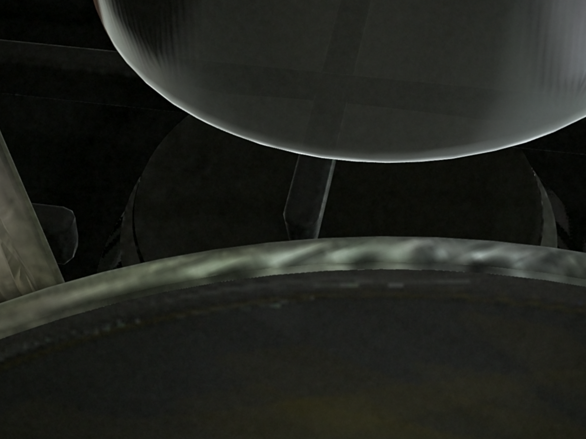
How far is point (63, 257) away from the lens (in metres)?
0.288

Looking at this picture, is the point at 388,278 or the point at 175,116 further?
the point at 175,116

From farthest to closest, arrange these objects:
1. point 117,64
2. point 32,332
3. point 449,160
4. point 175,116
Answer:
point 175,116, point 449,160, point 117,64, point 32,332

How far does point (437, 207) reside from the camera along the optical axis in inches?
13.11

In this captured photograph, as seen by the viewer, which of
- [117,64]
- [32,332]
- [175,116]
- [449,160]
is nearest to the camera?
[32,332]

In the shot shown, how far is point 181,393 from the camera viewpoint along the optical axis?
16.1 cm

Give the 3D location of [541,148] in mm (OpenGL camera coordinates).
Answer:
(56, 16, -308)

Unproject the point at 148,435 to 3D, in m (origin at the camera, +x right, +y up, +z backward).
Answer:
(-0.017, -0.026, -0.165)

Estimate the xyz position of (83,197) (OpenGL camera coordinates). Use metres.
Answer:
(-0.058, 0.006, -0.382)

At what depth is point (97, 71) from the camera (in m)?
0.316

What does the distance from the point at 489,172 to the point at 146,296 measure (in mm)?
202

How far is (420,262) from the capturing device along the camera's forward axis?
0.152 meters

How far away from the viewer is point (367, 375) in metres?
0.163

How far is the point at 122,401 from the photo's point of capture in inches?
6.27

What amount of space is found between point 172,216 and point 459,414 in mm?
177

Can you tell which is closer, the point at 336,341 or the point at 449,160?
the point at 336,341

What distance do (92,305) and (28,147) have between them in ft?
0.834

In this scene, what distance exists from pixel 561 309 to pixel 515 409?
1.9 centimetres

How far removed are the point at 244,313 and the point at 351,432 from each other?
2.6cm

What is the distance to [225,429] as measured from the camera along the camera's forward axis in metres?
0.168

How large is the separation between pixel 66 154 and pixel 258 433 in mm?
237

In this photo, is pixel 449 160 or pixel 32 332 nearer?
pixel 32 332

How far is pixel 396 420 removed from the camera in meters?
0.169
